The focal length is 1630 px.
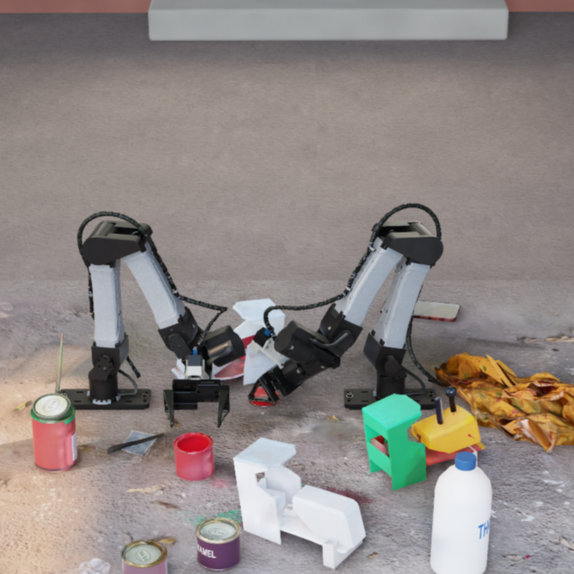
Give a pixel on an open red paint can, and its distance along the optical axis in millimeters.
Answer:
(192,446), 3304 millimeters

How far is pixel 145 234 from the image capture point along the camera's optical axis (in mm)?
3327

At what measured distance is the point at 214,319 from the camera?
334.5 centimetres

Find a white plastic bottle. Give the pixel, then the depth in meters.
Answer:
(461, 494), 2.872 meters

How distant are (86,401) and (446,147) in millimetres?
1819

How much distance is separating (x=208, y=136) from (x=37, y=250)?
944 millimetres

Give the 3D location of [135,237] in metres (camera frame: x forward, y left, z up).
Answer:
(3.322, 0.309, 0.101)

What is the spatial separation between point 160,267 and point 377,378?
529 millimetres

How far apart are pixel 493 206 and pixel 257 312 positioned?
1170 millimetres

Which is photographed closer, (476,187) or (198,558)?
(198,558)

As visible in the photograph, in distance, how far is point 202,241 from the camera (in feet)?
14.153

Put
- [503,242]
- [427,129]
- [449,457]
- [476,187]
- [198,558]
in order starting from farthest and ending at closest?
[427,129] > [476,187] > [503,242] > [449,457] > [198,558]

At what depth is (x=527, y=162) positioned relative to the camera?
4.826 metres

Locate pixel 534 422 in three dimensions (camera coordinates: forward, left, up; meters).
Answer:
(3.357, -0.509, -0.279)

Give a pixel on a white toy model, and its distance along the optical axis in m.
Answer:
(307, 512), 3.000 m

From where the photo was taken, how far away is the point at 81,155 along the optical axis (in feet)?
16.034

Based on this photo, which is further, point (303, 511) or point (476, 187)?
point (476, 187)

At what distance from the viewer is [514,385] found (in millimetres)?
3477

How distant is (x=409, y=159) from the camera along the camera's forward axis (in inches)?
190.83

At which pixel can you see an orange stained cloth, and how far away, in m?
(531,398), 3.431 m

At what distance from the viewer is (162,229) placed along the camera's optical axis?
14.396ft
